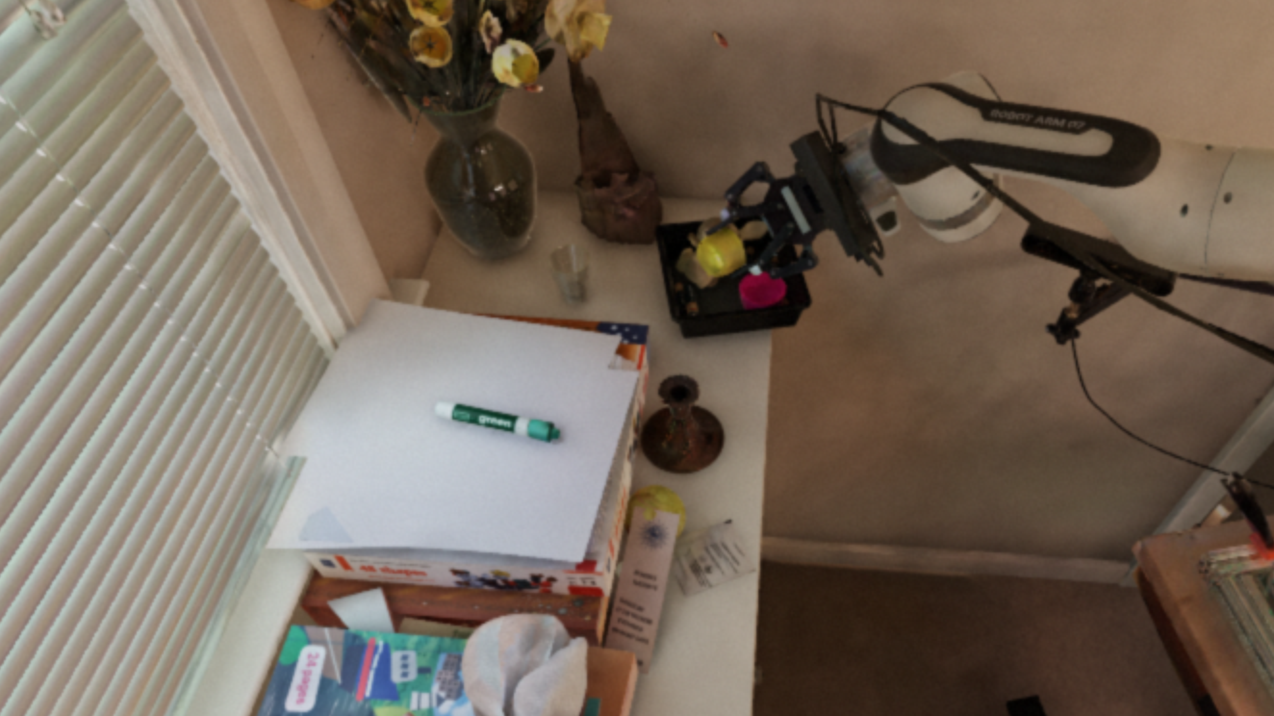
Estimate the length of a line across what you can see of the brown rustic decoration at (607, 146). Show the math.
Real size ≈ 21.8 cm
Edge pixels: (595, 82), (627, 244)
Apparent size = √((627 - 595)² + (244 - 82)²) = 165 px
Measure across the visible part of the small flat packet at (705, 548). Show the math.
Real size ≈ 6.3 cm
Edge pixels: (698, 529), (719, 584)
Apparent size = √((719 - 698)² + (584 - 529)²) = 59 px
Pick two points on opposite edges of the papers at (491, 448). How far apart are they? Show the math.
Real size ≈ 31.0 cm
Edge pixels: (297, 419), (615, 467)
Apparent size = √((615 - 297)² + (467 - 419)²) = 322 px
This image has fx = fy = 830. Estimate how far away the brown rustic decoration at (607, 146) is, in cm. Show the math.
Distance from the camera = focal length · real size / apparent size = 830 · 21.8 / 165 = 109.7 cm
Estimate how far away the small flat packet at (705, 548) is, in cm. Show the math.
Distance from the camera = focal length · real size / apparent size = 830 · 6.3 / 59 = 88.6 cm
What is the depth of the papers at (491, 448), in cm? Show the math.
Distance from the camera = focal length · real size / apparent size = 830 · 31.0 / 322 = 79.9 cm
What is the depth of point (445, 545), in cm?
72.4
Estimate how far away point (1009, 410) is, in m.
1.535
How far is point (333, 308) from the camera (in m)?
0.834
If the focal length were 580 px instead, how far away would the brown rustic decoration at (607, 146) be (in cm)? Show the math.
Distance from the camera = focal length · real size / apparent size = 580 · 21.8 / 165 = 76.6 cm
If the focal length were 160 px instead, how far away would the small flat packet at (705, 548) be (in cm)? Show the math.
Distance from the camera = focal length · real size / apparent size = 160 · 6.3 / 59 = 17.1 cm
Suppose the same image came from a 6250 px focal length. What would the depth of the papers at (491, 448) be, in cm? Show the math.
Distance from the camera = focal length · real size / apparent size = 6250 · 31.0 / 322 = 601.7 cm
